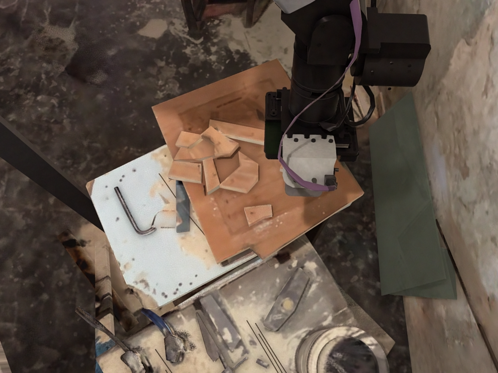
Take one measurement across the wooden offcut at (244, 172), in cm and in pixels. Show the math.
True span ≈ 6.1 cm
Opposite edges: (234, 190), (252, 159)
Span in the image = √((252 - 234)² + (190 - 159)²) = 36 px
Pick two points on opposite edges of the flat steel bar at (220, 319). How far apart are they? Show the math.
True span ≈ 9.5 cm
Opposite edges: (206, 296), (236, 345)
Span in the image = √((236 - 206)² + (345 - 296)²) = 57 px
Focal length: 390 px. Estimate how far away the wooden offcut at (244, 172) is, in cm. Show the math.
Distance from the camera = focal length · true span / span in the image = 390 · 6.1 / 36 = 66.1 cm
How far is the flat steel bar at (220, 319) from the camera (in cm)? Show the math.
Distance from the camera = focal length · true span / span in the image = 390 · 9.5 / 57 = 65.0 cm
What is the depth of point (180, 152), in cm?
67.2
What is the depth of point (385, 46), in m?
0.371
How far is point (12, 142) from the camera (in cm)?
63.3
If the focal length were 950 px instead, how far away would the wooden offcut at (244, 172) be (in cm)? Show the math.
Distance from the camera = focal length · true span / span in the image = 950 · 6.1 / 36 = 161.0 cm
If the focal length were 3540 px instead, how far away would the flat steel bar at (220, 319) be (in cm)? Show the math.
Distance from the camera = focal length · true span / span in the image = 3540 · 9.5 / 57 = 590.0 cm
